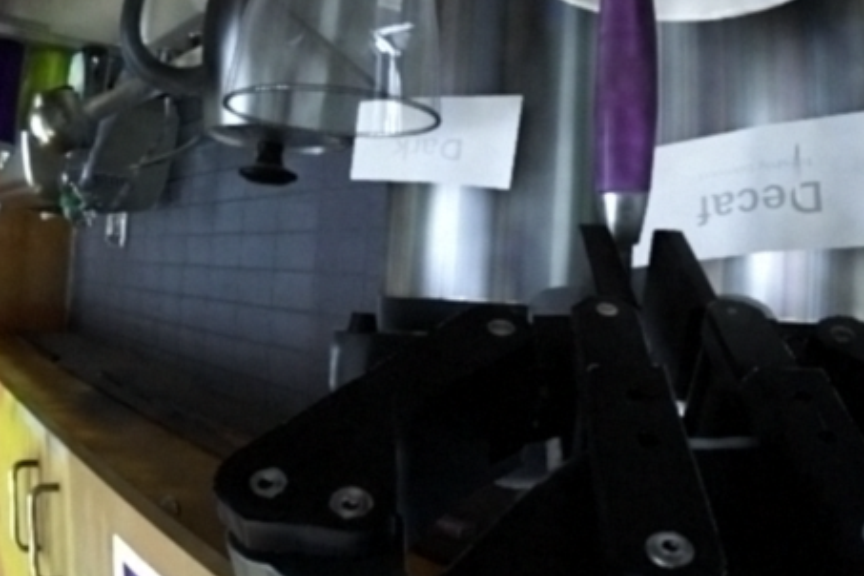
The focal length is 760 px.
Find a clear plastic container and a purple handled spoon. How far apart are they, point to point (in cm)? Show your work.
Clear plastic container: at (298, 65), depth ≈ 26.9 cm
Purple handled spoon: at (634, 157), depth ≈ 16.4 cm
Gap across the image ≈ 10.7 cm
Depth gap = 26.9 − 16.4 = 10.5 cm
Total distance = √(gap across the image² + depth gap²) = √(10.7² + 10.5²) = 15.0 cm
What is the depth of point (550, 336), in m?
0.126
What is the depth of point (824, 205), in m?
0.213
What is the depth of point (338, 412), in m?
0.097
